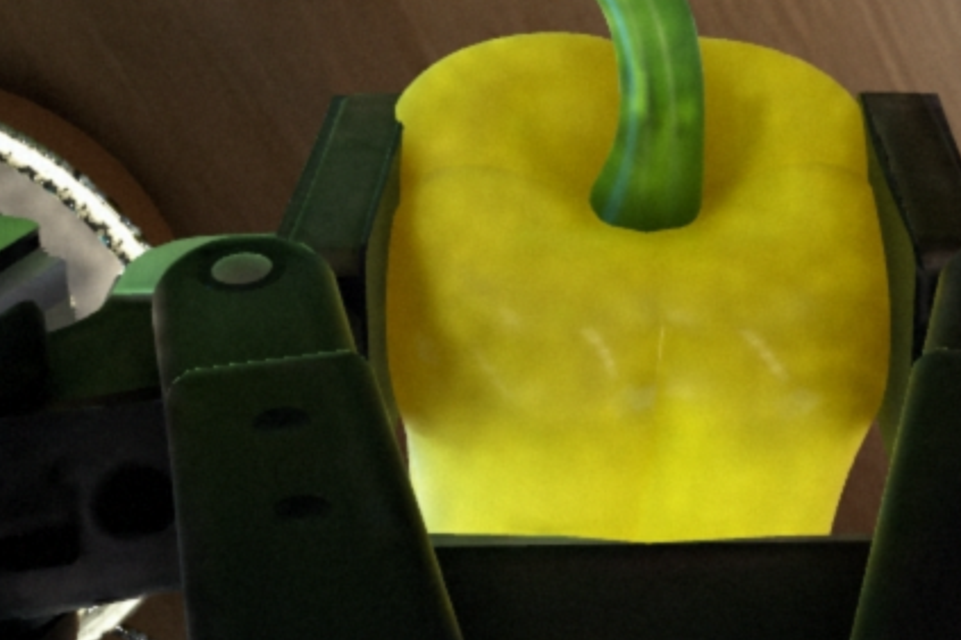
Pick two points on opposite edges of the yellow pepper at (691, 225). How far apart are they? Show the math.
Real size ≈ 3.9 cm
Edge pixels: (393, 225), (878, 225)
Size in the image = 878 − 393 = 485 px
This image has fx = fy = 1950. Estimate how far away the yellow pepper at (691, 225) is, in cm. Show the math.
Distance from the camera = focal length × real size ÷ size in the image = 1950 × 3.9 ÷ 485 = 15.7 cm
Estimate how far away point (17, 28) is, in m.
0.30
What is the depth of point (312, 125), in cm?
30.6
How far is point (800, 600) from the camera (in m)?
0.10
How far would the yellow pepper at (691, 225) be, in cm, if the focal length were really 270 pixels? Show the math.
Distance from the camera = focal length × real size ÷ size in the image = 270 × 3.9 ÷ 485 = 2.2 cm
